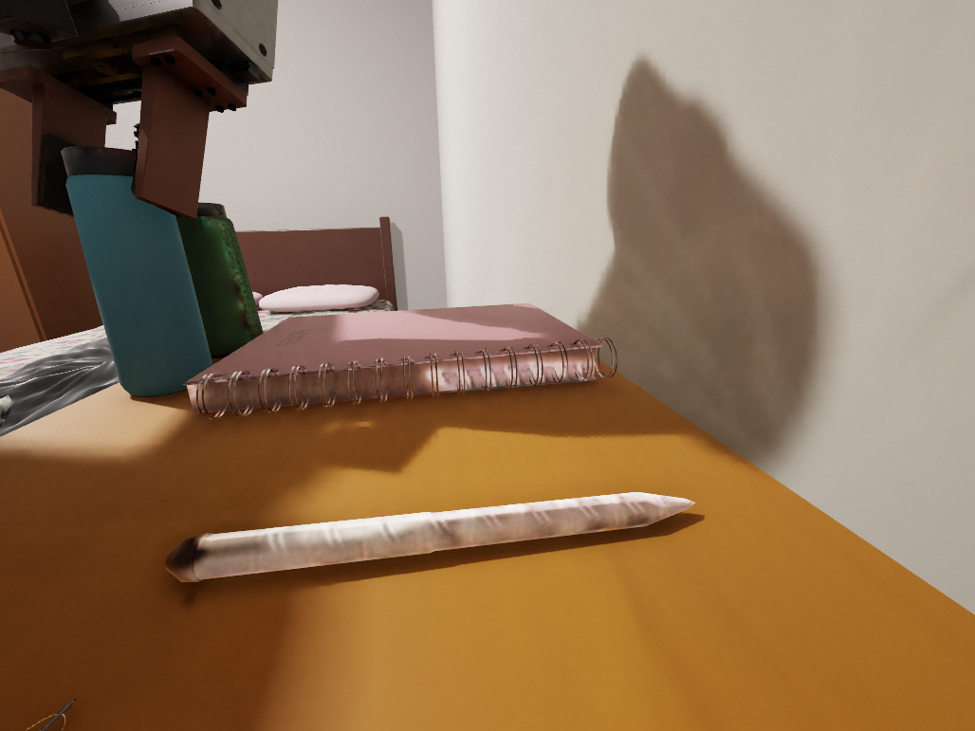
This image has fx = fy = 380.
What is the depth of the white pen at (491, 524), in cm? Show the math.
Physical size ≈ 12.7 cm
Edge pixels: (194, 558), (695, 502)
Size in the image = √((695 − 194)² + (558 − 502)²) = 504 px
Depth = focal length × physical size / size in the image = 380 × 12.7 / 504 = 9.6 cm
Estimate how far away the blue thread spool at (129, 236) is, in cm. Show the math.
Physical size ≈ 12.2 cm
Edge pixels: (106, 147), (171, 393)
Size in the image = √((171 − 106)² + (393 − 147)²) = 254 px
Depth = focal length × physical size / size in the image = 380 × 12.2 / 254 = 18.3 cm
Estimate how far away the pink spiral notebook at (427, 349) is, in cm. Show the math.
Physical size ≈ 20.3 cm
Edge pixels: (200, 373), (584, 334)
Size in the image = √((584 − 200)² + (373 − 334)²) = 386 px
Depth = focal length × physical size / size in the image = 380 × 20.3 / 386 = 20.0 cm
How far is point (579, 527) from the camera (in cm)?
9.9
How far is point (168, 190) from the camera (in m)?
0.184
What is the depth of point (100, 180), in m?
0.177
